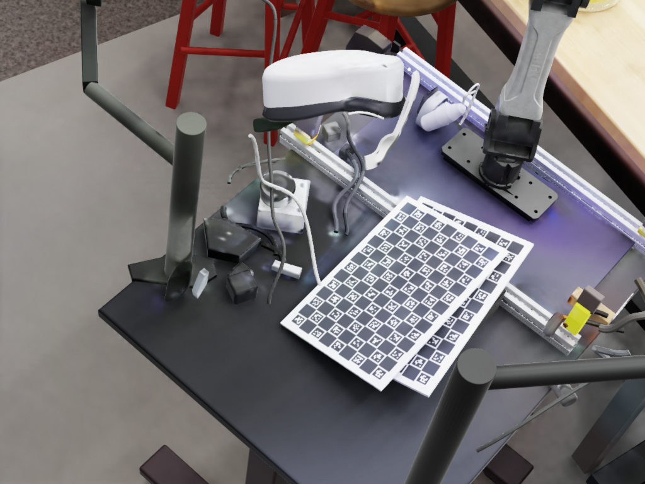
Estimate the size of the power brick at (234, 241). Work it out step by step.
Physical size: about 8.8 cm
Edges: (204, 235), (259, 247)
Size in pixels = sqrt((259 - 204)^2 + (247 - 235)^2) = 56 px
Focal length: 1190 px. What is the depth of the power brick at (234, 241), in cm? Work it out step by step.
Distance from the camera = focal length * physical size / size in pixels = 1190 * 8.8 / 56 = 187.0 cm
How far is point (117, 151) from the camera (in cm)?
295.6
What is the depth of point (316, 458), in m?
1.70
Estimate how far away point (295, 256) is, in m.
1.88
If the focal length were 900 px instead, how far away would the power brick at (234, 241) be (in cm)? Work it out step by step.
Distance from the camera = focal length * physical size / size in pixels = 900 * 8.8 / 56 = 141.4 cm
